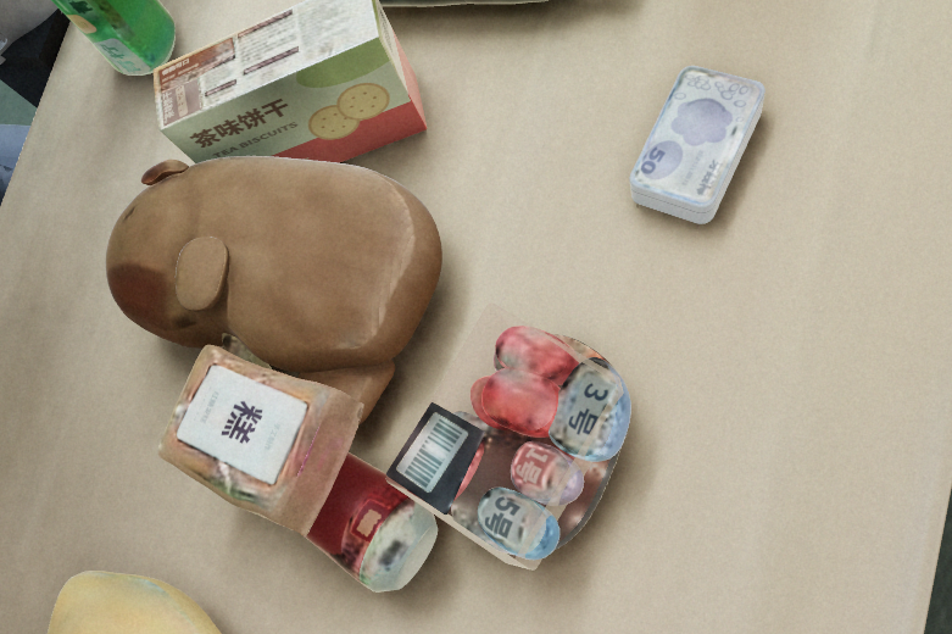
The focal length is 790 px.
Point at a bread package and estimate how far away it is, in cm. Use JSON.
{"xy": [234, 438], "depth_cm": 42.9}
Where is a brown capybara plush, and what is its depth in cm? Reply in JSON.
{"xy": [265, 273], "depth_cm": 45.8}
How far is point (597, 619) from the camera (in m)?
0.427
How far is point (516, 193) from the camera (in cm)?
50.3
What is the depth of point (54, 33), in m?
0.683
